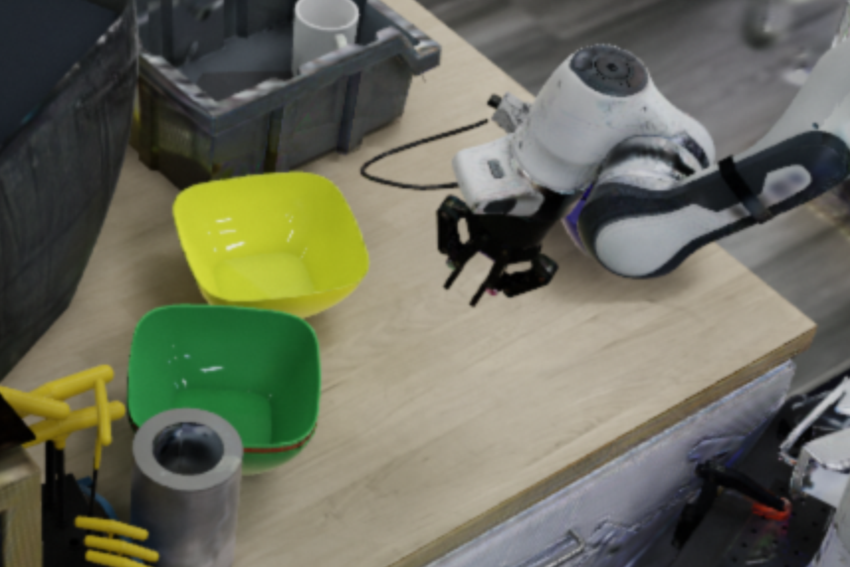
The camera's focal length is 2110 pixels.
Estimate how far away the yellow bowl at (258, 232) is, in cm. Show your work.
Real size ≈ 19.7 cm
Edge pixels: (186, 261), (360, 232)
Apparent size = √((360 - 186)² + (261 - 232)²) = 176 px
Distance = focal length × real size / apparent size = 2110 × 19.7 / 176 = 236.2 cm
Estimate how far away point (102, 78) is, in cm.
222.0
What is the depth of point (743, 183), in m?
1.822
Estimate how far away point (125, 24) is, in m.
2.248
